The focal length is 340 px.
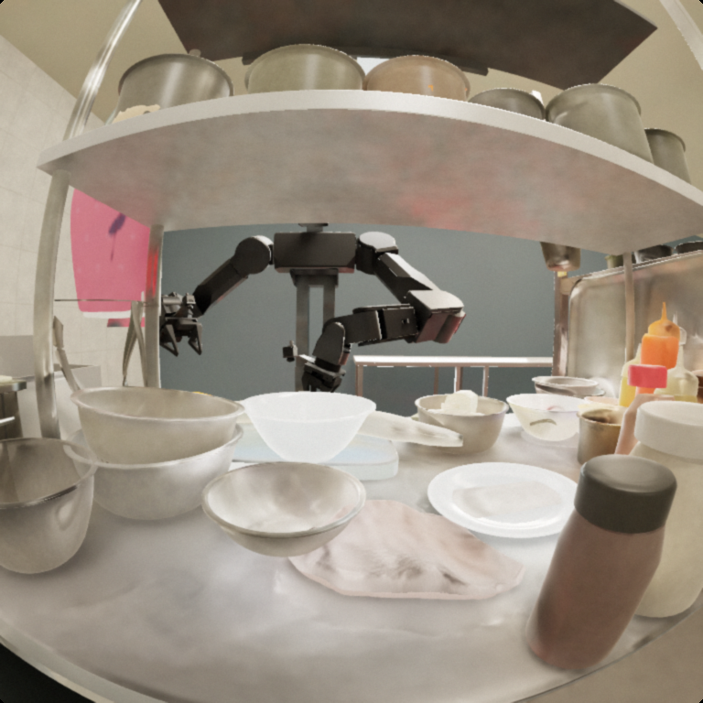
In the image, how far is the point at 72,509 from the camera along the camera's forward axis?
18.3 cm

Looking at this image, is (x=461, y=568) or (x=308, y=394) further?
(x=308, y=394)

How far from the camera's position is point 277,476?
359mm

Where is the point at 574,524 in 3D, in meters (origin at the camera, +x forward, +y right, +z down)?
(0.138, 0.119, 0.093)

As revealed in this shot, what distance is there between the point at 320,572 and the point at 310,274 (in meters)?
1.037

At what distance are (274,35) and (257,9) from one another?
84 millimetres

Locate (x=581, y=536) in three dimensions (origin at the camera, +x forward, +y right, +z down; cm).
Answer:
(12.8, 11.8, 9.5)

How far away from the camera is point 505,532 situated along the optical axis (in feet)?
0.868

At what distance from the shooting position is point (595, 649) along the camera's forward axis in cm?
10.3

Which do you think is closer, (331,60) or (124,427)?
(124,427)

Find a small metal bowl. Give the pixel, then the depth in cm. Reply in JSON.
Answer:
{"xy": [274, 494], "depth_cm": 34.8}

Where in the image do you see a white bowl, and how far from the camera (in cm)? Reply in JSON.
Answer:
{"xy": [308, 438], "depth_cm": 39.6}

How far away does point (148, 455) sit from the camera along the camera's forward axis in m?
0.271

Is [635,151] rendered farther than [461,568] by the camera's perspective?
Yes

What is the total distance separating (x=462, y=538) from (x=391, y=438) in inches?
10.08

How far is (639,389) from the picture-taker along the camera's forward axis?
0.420 m

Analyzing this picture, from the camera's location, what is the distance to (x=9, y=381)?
72.8 centimetres

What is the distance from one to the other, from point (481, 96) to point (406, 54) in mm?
387

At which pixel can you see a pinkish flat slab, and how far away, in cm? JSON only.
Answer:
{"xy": [398, 542], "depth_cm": 24.2}

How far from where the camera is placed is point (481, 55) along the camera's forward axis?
0.514 meters
